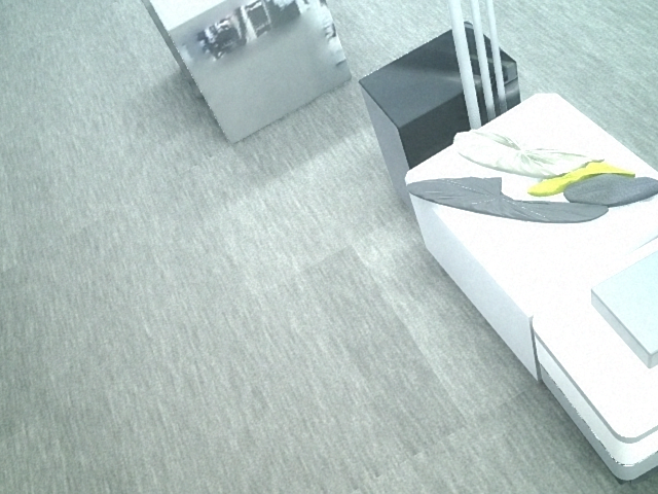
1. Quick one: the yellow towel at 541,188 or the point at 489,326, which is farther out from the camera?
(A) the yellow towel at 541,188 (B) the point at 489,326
(B) the point at 489,326
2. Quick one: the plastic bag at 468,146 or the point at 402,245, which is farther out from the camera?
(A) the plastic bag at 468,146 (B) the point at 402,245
(B) the point at 402,245
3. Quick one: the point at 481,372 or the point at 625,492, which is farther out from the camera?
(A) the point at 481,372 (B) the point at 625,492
(A) the point at 481,372
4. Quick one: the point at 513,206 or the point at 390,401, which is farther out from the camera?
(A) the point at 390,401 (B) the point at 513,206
(A) the point at 390,401
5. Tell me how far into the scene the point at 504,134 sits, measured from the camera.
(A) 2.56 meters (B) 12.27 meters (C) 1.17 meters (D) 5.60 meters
(A) 2.56 meters
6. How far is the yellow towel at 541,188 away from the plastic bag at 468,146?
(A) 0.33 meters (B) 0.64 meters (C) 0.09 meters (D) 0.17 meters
(A) 0.33 meters
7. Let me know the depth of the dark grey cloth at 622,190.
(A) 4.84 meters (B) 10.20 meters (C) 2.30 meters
(C) 2.30 meters
